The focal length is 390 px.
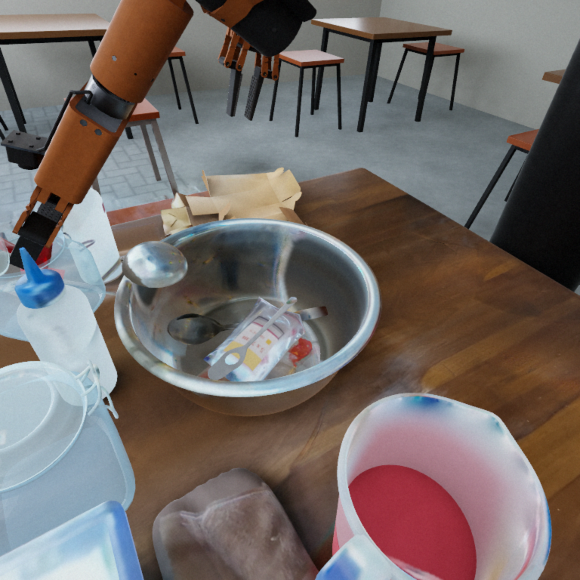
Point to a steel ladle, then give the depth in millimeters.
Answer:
(157, 270), 379 millimeters

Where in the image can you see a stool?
[146, 115]

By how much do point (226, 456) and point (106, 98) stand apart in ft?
1.05

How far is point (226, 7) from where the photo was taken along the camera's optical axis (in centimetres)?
27.5

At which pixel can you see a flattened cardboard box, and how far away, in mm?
(232, 195), 706 mm

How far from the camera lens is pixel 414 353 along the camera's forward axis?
0.46 meters

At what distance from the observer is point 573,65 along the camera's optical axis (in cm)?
49.7

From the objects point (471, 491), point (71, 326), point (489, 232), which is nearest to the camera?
point (471, 491)

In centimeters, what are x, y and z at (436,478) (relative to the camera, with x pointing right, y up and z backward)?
(11.0, -14.2, -29.2)

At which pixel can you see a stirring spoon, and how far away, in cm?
(217, 372), 39.8 cm

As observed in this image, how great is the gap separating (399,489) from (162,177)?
2.22 metres

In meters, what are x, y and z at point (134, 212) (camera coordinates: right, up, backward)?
(-0.400, 0.198, -0.992)

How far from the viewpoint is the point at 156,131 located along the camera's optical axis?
1.67 metres

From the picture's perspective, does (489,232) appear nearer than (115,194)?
Yes

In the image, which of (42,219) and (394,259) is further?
(394,259)

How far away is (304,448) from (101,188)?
2106 mm

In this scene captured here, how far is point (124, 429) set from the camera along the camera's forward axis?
1.219 feet

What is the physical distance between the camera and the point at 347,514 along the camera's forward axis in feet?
0.65

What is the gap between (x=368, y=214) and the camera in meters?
0.70

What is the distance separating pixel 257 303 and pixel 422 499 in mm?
268

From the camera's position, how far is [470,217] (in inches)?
71.03
